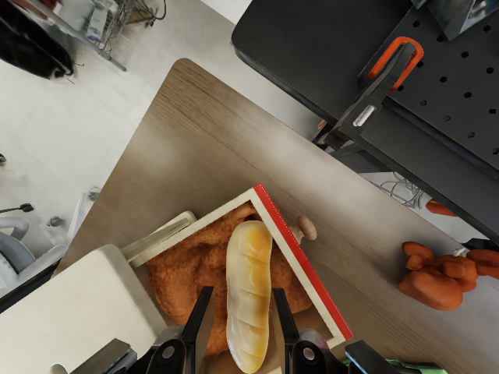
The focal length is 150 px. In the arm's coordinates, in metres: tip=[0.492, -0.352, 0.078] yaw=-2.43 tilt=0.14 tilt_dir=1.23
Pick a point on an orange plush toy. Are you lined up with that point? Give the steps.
Orange plush toy: pixel (436, 276)
Spot straight below the gripper: (247, 280)
Error right in the image ≈ 0.167 m
Error up in the image ≈ -0.007 m, ignoring height (the point only appears above the landing spot because of the viewpoint)
Image right, in the arm's axes = (cos(yaw), sin(yaw)) = (cos(-2.43), sin(-2.43)) = (-0.757, -0.653)
Image up, in the arm's axes = (-sin(yaw), cos(yaw)) = (0.653, -0.757)
Move = error right × image right + error up × image up = 0.167 × (-0.757, -0.653) + (-0.007) × (0.653, -0.757) = (-0.131, -0.104) m
Goal = tip + move = (0.492, -0.352) + (-0.131, -0.104) = (0.361, -0.456) m
Distance to move = √((-0.131)² + (-0.104)²) = 0.167 m
Lined up (within 0.02 m)? 0.167 ≥ 0.02, so no
